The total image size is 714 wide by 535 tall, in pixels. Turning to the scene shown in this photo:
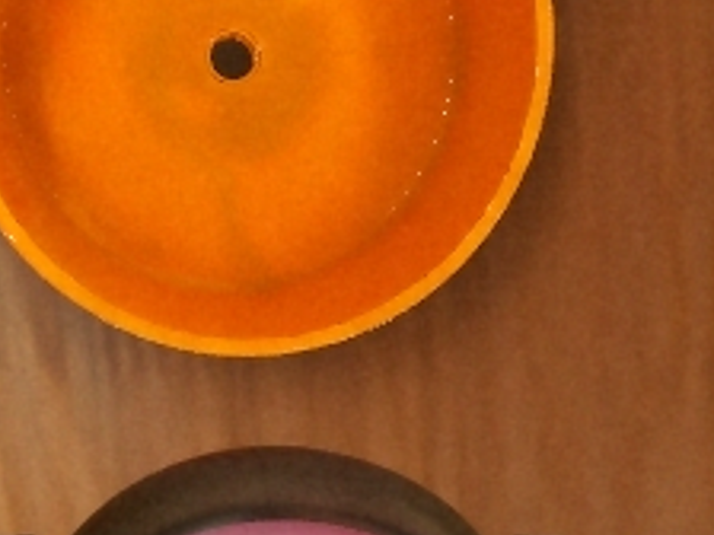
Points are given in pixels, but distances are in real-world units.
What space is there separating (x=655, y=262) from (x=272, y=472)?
0.432 ft

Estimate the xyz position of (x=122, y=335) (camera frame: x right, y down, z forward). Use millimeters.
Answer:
(-41, 12, 227)

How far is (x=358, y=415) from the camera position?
0.23 metres

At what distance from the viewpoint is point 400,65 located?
8.64 inches

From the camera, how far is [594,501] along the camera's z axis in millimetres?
244

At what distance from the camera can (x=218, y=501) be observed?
11.8cm

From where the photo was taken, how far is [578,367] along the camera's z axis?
0.24 meters

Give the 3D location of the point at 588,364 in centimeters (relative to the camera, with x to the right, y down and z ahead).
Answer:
(4.1, 1.8, 23.8)

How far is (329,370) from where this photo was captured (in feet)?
0.76

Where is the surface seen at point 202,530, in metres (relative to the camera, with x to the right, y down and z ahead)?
(-0.014, 0.024, 0.117)

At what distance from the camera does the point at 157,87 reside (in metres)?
0.21

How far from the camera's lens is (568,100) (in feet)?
0.75

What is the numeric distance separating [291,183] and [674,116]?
0.07m

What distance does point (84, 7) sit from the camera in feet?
0.68
